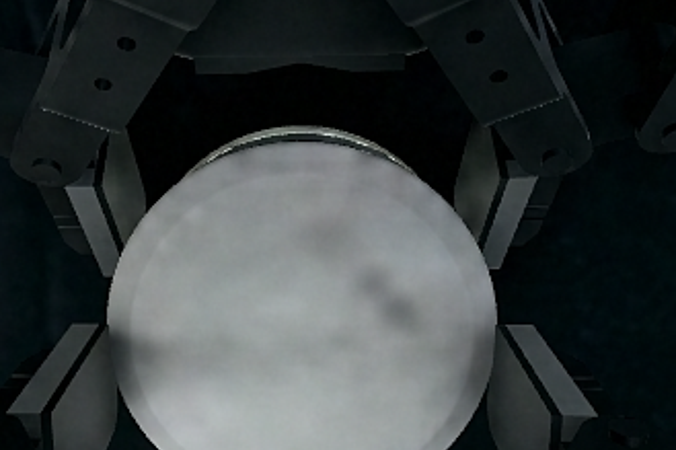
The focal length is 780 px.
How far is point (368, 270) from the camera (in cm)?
14.1
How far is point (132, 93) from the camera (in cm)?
11.0
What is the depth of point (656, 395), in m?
0.194
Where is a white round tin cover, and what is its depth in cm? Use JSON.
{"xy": [274, 395], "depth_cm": 14.7}
